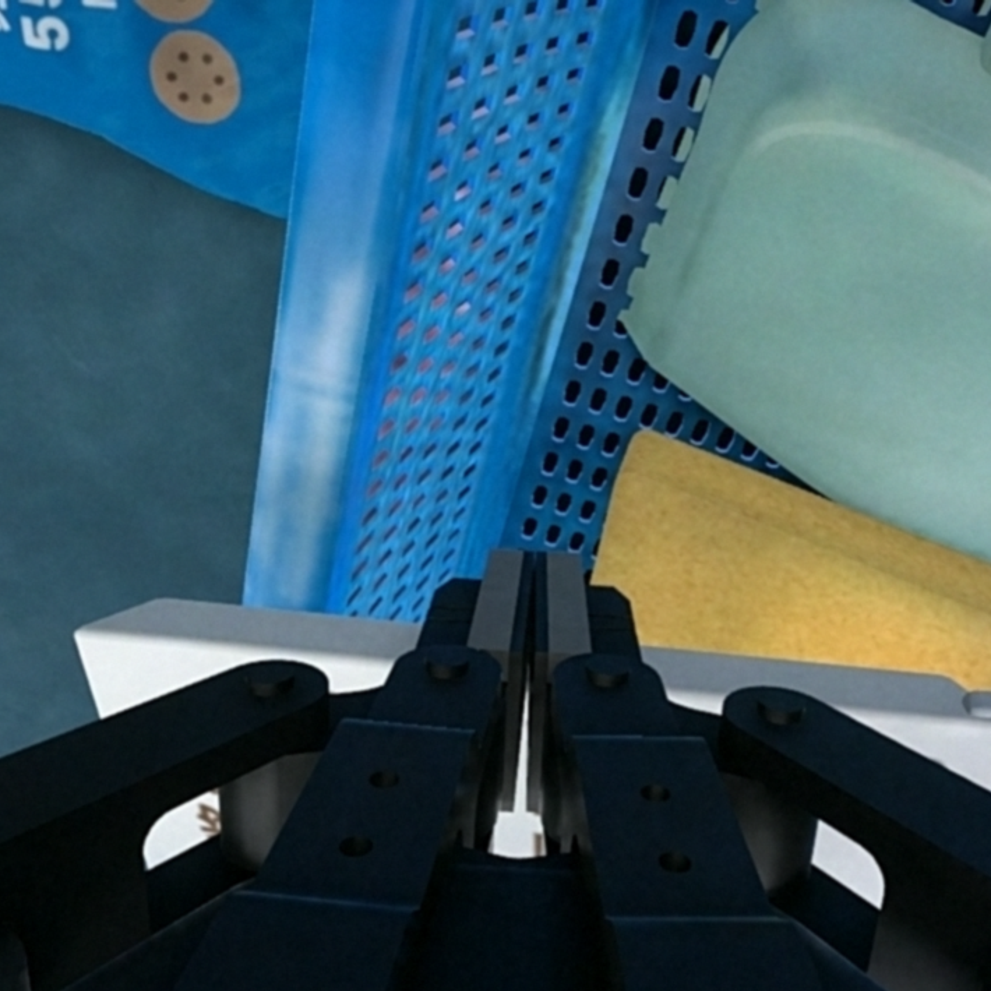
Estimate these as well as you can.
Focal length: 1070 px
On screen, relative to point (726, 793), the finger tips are higher.
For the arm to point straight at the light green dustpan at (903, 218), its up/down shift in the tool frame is 2.1 in up.
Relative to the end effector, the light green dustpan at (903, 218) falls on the right.
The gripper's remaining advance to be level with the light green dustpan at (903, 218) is 3.7 in.
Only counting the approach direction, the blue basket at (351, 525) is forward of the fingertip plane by 2.4 in.
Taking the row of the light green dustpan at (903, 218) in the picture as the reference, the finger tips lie below it.
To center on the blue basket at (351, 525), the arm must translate left.
